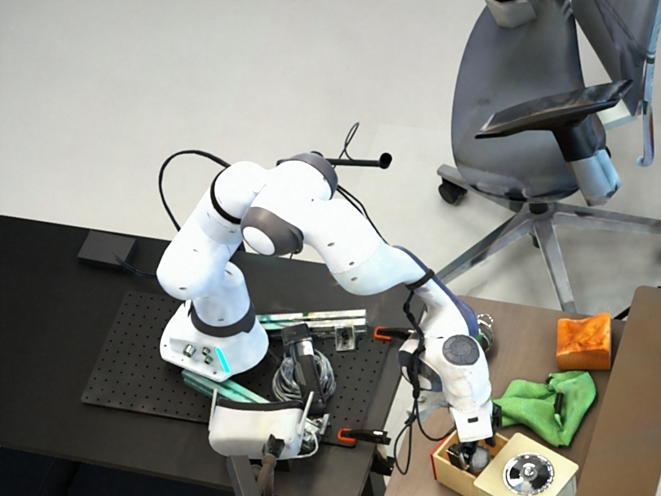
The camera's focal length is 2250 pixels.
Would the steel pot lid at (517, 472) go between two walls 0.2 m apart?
Yes
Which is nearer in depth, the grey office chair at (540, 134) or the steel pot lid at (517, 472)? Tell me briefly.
The steel pot lid is in front.
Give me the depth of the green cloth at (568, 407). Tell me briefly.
Estimated at 4.54 m.
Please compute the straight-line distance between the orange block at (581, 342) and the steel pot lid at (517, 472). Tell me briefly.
I'd say 0.37 m.
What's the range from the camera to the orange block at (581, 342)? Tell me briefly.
About 4.57 m from the camera.
